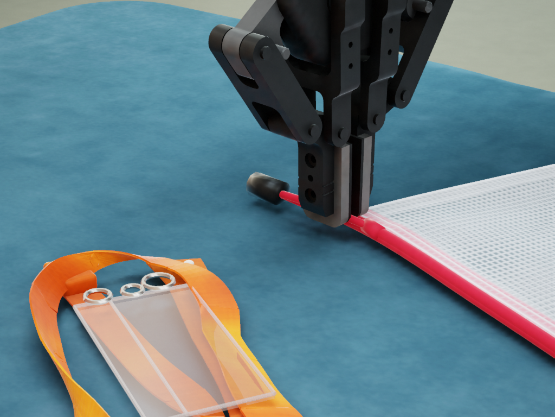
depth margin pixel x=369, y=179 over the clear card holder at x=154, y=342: 9.7 cm
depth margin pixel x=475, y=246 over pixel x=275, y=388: 9.4 cm
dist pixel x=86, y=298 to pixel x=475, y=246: 16.3 cm
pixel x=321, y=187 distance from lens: 60.3 cm
